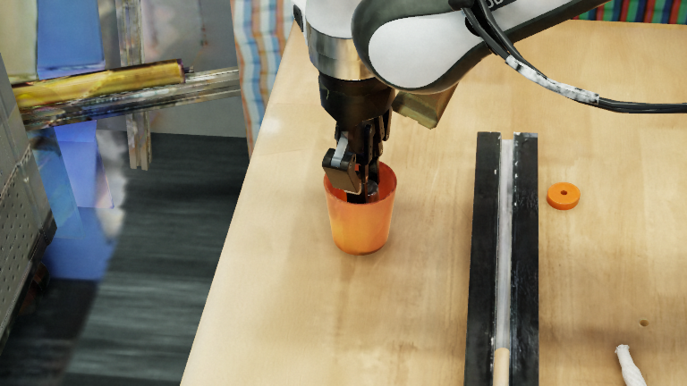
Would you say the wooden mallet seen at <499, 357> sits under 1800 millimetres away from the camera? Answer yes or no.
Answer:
yes
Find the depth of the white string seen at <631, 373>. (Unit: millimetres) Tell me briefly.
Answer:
Somewhere near 1055 millimetres.
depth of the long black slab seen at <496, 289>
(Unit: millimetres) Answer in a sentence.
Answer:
It's roughly 1089 millimetres from the lens.
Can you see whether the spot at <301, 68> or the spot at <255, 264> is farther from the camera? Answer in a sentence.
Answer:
That's the spot at <301, 68>.
